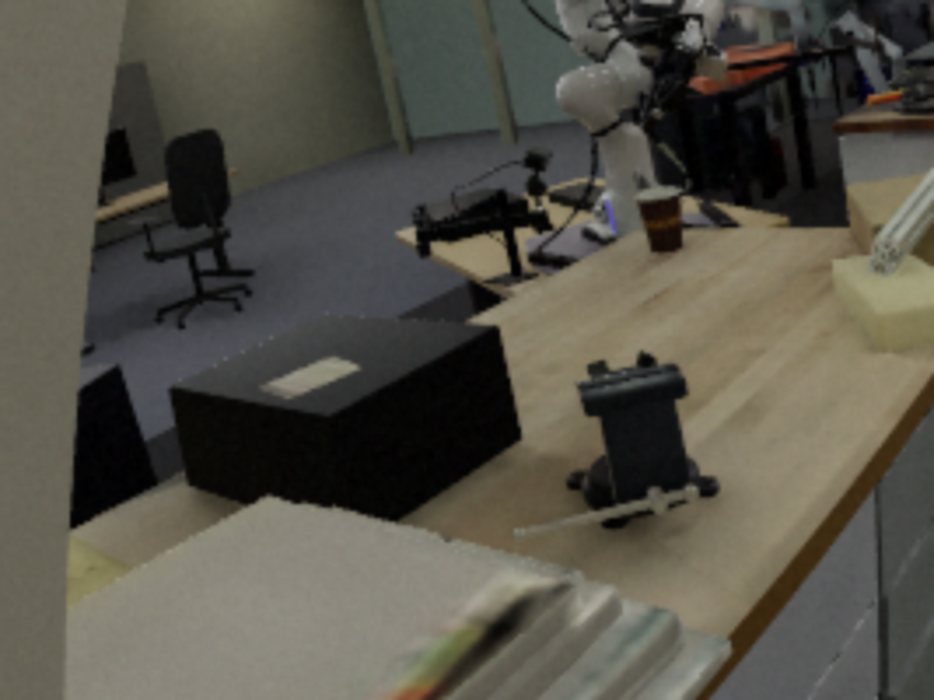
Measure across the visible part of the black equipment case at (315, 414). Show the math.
Real span ≈ 41.3 cm
Opposite edges: (171, 406), (521, 427)
Apparent span = √((521 − 171)² + (427 − 406)²) = 351 px
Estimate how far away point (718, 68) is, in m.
1.79
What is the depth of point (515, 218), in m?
1.75
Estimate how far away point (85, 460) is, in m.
2.19
